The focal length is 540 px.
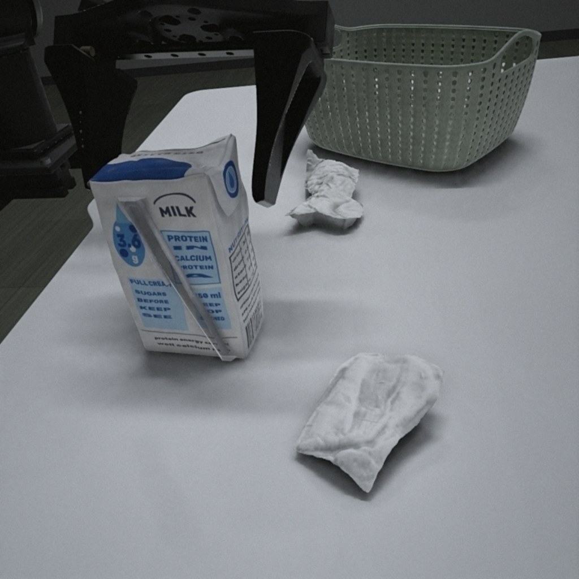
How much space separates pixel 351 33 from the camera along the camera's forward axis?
581 mm

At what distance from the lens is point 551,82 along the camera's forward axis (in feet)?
2.155

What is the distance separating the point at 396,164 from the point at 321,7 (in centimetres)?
25.8

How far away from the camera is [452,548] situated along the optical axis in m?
0.201

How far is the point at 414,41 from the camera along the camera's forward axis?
1.854 feet

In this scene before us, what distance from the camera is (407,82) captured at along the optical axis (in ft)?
1.412

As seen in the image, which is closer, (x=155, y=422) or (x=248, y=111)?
(x=155, y=422)

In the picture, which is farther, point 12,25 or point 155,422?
point 12,25

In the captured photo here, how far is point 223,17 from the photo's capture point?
25.3cm

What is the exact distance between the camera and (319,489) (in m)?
0.228

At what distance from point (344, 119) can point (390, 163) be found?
5.8cm

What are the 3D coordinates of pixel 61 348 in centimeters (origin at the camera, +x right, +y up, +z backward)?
(-13.8, -3.6, -32.7)

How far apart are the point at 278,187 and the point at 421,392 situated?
0.398ft

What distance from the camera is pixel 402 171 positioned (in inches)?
19.21

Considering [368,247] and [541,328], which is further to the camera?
[368,247]

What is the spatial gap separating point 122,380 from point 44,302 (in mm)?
114

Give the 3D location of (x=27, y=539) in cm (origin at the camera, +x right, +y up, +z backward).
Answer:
(-10.8, -10.4, -22.3)
